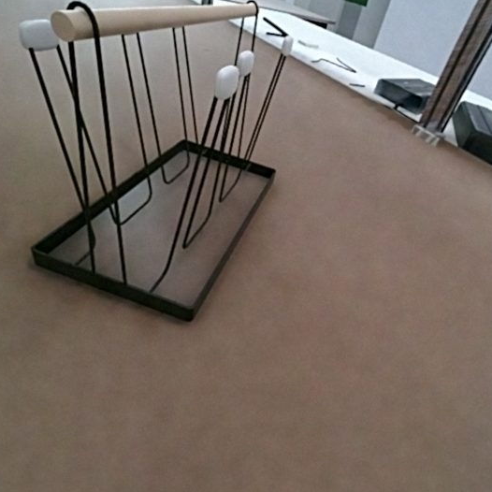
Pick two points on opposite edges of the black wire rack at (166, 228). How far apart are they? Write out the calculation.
True size ≈ 19.1 cm
Edges: (155, 7), (155, 310)
Size in pixels = 310 - 7 = 303 px
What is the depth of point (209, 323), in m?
0.239
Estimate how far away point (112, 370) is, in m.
0.199
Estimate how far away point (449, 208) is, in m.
0.474
